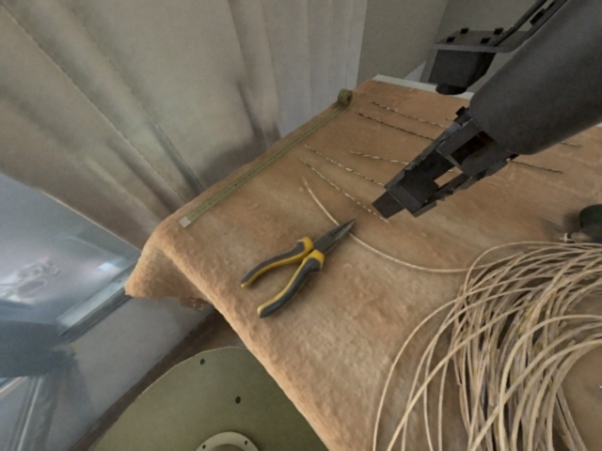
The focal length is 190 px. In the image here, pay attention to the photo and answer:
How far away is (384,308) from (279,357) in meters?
0.114

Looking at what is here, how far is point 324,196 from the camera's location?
0.285 meters

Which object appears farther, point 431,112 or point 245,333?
point 431,112

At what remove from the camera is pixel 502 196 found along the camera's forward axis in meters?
0.256

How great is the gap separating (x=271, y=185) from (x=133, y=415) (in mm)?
629

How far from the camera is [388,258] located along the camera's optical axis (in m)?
0.223

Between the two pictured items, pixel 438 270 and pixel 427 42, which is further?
pixel 427 42

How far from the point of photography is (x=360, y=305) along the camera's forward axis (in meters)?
0.197

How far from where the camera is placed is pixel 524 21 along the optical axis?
0.078 metres

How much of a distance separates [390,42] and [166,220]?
1.059 metres

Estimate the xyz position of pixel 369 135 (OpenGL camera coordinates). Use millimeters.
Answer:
(130, 172, -360)

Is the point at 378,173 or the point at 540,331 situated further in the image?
the point at 378,173

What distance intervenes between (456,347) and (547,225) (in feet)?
0.694

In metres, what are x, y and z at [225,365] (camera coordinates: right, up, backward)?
(-0.192, -0.356, -0.476)

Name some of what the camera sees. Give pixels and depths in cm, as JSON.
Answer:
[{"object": "green measuring tape", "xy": [186, 220], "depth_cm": 28.1}]

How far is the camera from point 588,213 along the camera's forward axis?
0.213 m

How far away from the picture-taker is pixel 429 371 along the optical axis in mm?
164

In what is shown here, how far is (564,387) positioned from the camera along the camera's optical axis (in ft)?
0.495
